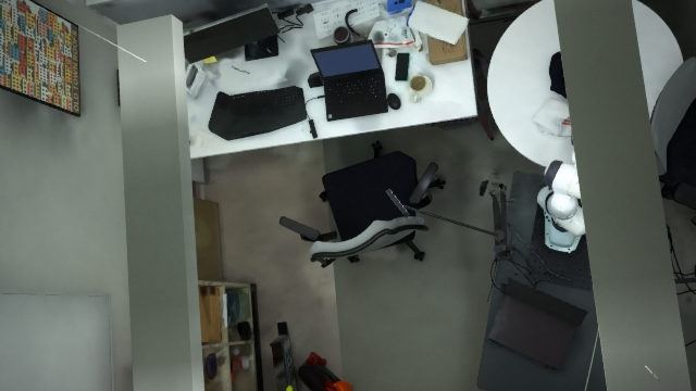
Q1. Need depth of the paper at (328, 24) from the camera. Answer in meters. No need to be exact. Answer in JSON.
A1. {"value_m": 4.2}

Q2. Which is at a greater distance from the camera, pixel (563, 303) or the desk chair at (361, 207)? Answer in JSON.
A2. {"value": "desk chair at (361, 207)"}

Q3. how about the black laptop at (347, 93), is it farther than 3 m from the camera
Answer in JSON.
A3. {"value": true}

